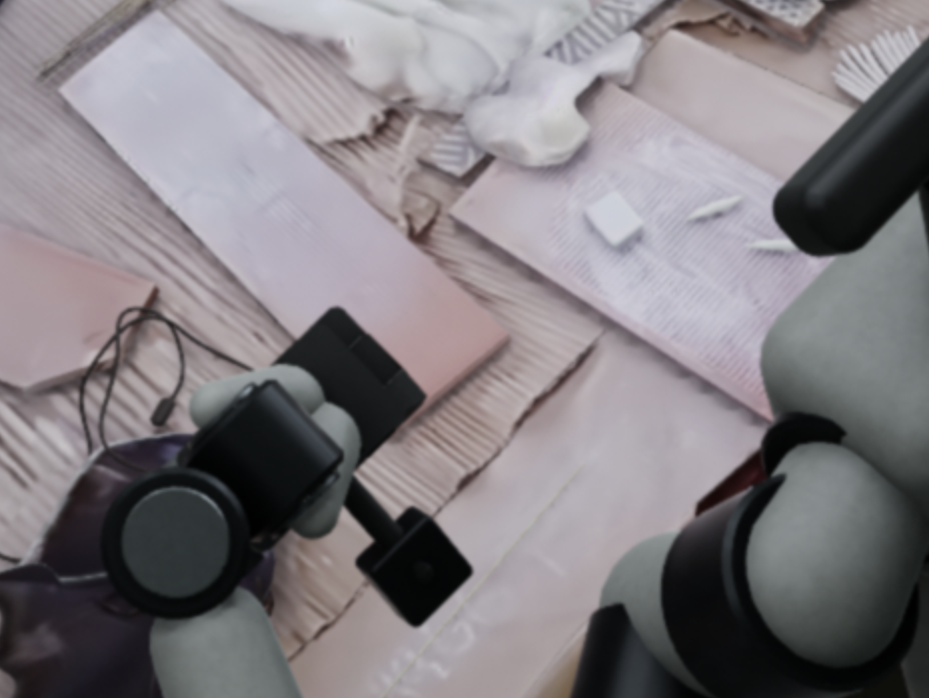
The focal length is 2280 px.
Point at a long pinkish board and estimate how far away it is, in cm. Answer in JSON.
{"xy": [420, 313], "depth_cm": 164.8}
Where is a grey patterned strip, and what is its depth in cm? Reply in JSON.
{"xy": [630, 7], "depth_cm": 177.3}
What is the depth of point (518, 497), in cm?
155.6
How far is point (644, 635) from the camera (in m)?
1.05
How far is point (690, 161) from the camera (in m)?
1.66
